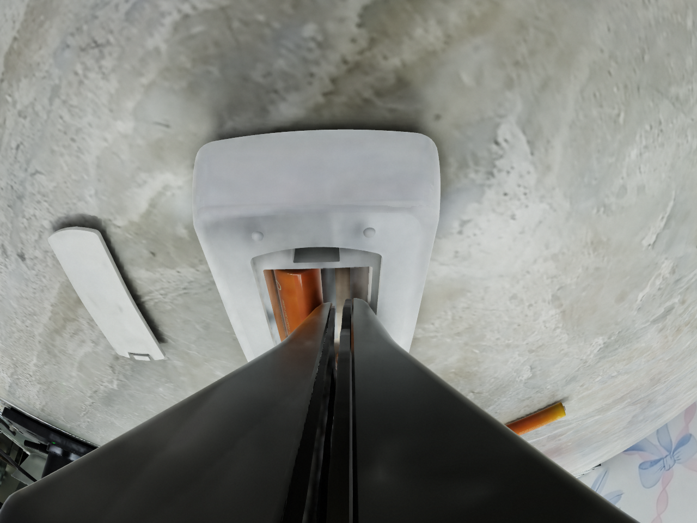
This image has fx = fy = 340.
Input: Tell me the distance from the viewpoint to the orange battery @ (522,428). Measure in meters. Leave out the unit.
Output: 0.177
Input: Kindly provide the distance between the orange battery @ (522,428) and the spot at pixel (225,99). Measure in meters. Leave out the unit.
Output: 0.228
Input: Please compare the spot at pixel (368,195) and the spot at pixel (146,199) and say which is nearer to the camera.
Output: spot at pixel (368,195)
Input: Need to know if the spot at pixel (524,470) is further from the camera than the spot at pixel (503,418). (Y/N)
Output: N
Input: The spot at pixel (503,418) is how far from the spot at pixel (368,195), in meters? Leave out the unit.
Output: 0.191
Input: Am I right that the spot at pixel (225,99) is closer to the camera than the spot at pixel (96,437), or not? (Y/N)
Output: Y
